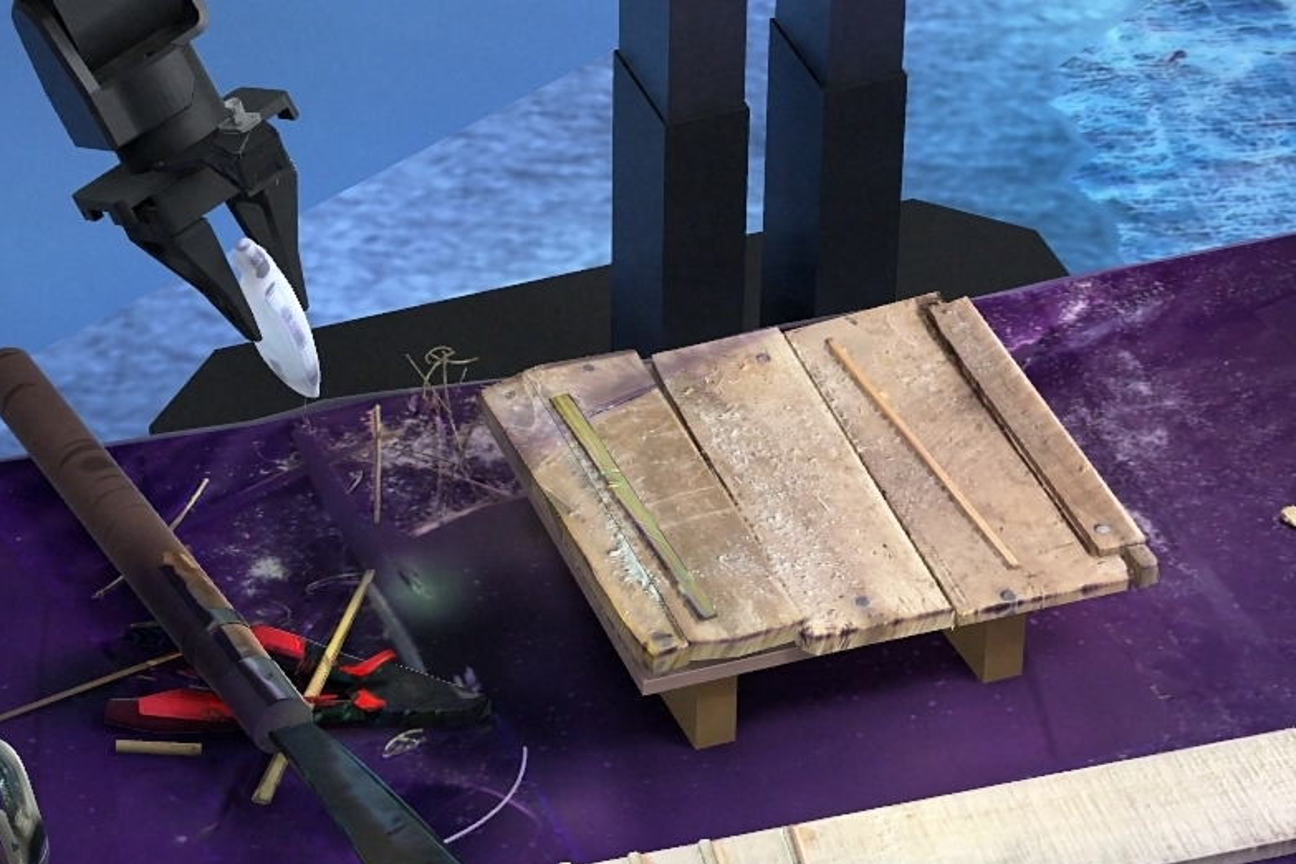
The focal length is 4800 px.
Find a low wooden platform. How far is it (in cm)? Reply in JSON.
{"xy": [750, 470], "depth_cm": 227.7}
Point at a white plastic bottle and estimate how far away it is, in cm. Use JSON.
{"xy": [283, 307], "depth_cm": 229.2}
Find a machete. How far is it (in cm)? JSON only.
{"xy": [325, 763], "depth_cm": 217.2}
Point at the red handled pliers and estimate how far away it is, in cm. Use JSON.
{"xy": [386, 684], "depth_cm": 225.6}
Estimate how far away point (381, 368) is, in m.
3.034
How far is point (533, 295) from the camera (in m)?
3.092
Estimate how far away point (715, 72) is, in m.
2.615
